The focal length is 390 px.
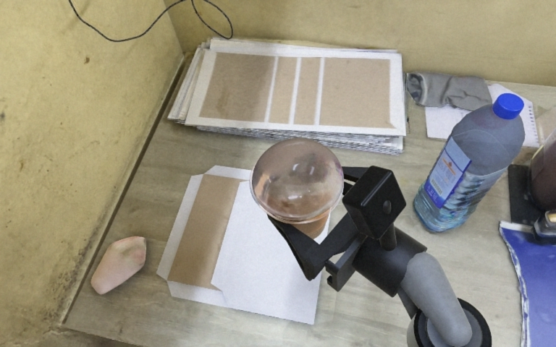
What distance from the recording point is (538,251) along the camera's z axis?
24.85 inches

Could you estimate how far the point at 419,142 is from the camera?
2.503ft

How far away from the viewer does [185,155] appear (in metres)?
0.788

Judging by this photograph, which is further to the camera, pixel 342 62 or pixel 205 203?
pixel 342 62

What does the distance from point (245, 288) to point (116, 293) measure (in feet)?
0.723

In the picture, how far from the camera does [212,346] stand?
1.972ft

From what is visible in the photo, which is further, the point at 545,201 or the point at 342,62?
the point at 342,62

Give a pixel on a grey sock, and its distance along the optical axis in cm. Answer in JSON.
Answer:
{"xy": [442, 84], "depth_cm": 81.7}

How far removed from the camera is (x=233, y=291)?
2.085 feet

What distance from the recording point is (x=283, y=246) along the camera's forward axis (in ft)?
2.192

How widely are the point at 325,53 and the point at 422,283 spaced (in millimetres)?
617

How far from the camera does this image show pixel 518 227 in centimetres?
65.7

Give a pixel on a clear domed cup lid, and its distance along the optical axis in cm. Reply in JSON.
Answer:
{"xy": [297, 181], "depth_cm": 33.4}

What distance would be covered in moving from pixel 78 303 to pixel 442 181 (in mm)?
616

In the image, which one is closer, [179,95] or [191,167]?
[191,167]

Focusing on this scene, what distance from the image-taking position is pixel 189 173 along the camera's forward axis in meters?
0.764

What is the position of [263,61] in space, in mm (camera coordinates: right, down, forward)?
(-32, -239, 827)

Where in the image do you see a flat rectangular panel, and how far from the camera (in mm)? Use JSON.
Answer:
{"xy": [289, 97], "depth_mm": 771}

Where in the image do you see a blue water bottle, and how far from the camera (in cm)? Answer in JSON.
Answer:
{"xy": [481, 145], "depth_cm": 48.1}

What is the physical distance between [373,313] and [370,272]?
0.959ft

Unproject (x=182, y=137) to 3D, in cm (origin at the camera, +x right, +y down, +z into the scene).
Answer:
(-19.8, -7.5, 81.1)
